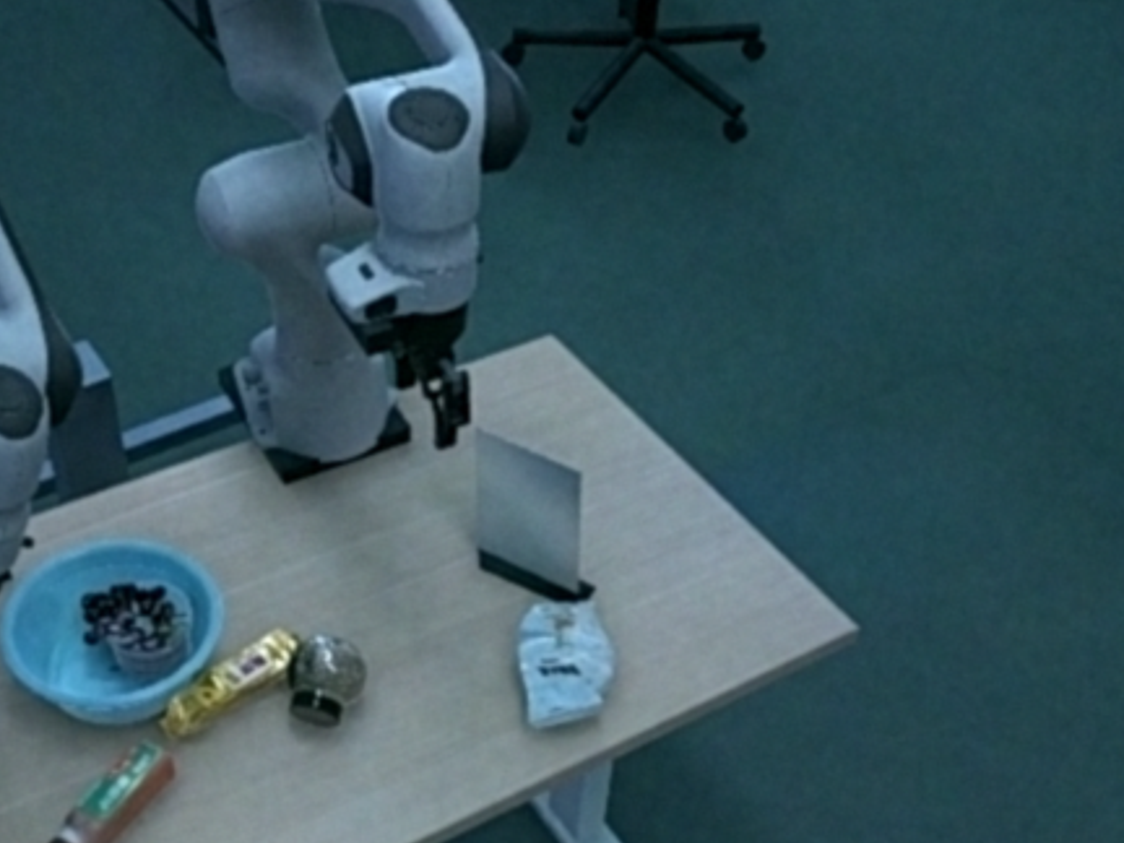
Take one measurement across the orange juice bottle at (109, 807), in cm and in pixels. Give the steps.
Actual span ~ 12.5 cm
Opposite edges: (75, 842), (166, 752)
Apparent span = sqrt((166 - 75)**2 + (842 - 752)**2) = 128 px
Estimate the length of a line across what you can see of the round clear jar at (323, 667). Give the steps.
Actual span ~ 8.2 cm
Opposite edges: (288, 659), (366, 678)
Apparent span = sqrt((366 - 288)**2 + (678 - 659)**2) = 80 px
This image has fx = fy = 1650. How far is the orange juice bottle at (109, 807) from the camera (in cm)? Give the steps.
Distance from the camera = focal length * actual span / apparent span = 1650 * 12.5 / 128 = 161.1 cm
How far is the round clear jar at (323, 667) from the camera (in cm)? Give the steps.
Distance from the camera = focal length * actual span / apparent span = 1650 * 8.2 / 80 = 169.1 cm
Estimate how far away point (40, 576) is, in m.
1.749
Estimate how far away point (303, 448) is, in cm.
196.1
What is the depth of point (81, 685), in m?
1.752
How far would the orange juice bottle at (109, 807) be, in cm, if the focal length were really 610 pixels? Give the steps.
Distance from the camera = focal length * actual span / apparent span = 610 * 12.5 / 128 = 59.6 cm
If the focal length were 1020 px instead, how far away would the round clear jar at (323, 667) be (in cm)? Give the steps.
Distance from the camera = focal length * actual span / apparent span = 1020 * 8.2 / 80 = 104.5 cm
